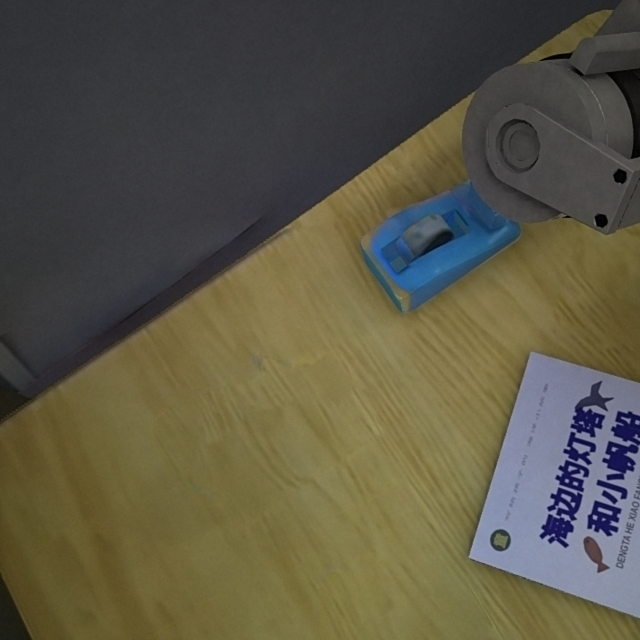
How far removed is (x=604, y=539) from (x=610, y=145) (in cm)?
32.6

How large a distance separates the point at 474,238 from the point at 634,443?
0.172 metres

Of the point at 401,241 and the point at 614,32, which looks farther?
the point at 401,241

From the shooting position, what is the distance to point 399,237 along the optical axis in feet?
2.042

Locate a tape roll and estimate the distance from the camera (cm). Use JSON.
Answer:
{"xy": [414, 241], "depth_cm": 61.1}

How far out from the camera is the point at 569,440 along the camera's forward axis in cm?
59.8

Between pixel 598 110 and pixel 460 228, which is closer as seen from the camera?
pixel 598 110

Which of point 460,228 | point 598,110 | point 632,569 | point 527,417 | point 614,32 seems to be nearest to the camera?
point 598,110

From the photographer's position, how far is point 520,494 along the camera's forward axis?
592 millimetres

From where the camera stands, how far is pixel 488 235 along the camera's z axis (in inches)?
24.89

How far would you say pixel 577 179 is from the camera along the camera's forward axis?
329mm

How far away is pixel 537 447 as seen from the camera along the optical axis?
1.967 feet

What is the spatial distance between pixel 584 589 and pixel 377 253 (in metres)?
0.255

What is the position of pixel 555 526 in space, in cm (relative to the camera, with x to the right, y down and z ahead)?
(15.1, 13.3, 58.3)

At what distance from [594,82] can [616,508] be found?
334 mm

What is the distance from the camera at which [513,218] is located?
35.9cm

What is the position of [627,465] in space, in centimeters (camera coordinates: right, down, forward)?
(19.9, 9.4, 58.7)

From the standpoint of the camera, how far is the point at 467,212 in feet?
2.094
